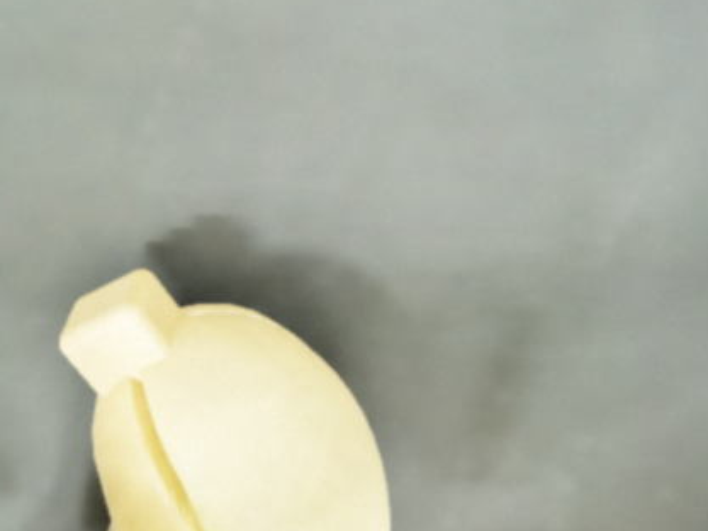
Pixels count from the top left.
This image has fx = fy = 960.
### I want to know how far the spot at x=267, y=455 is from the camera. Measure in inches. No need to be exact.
Roughly 4 in.

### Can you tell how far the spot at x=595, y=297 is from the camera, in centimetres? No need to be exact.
Roughly 13 cm from the viewpoint.

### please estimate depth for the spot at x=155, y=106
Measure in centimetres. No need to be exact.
11 cm or so.

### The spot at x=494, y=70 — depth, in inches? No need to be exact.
Its depth is about 4 in.

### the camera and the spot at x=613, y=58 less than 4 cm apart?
nope

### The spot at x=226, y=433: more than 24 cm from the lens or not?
nope

